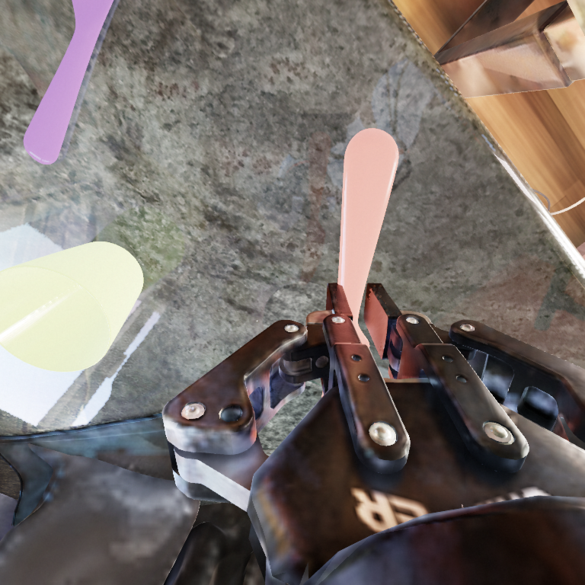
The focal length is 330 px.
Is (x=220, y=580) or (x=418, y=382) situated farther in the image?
(x=220, y=580)

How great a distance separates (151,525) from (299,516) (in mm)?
361

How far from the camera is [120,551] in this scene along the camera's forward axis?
30.9cm

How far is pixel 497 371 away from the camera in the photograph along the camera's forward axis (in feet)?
0.389

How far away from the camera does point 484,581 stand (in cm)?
3.4

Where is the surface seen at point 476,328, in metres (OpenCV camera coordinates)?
(0.067, 0.013, 0.121)

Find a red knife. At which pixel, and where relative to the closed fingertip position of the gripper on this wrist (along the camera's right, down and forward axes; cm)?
(363, 196), offset (0.0, -4.5, -2.9)

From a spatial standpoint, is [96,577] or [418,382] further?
[96,577]

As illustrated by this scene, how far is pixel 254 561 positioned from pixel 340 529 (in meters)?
0.483

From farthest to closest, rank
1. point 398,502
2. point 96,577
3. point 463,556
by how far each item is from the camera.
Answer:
point 96,577 > point 398,502 > point 463,556

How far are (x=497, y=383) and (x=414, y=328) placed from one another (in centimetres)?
3.6

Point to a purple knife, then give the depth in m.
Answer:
(51, 135), 0.229 m

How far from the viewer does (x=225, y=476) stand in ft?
0.251

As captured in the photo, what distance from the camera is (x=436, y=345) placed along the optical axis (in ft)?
0.341

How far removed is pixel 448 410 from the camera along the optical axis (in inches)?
3.31

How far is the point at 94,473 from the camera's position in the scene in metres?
0.348

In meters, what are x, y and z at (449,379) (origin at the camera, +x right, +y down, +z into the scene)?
(0.042, 0.023, 0.089)

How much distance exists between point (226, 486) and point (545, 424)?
3.94 inches

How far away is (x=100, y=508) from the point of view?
0.325 meters
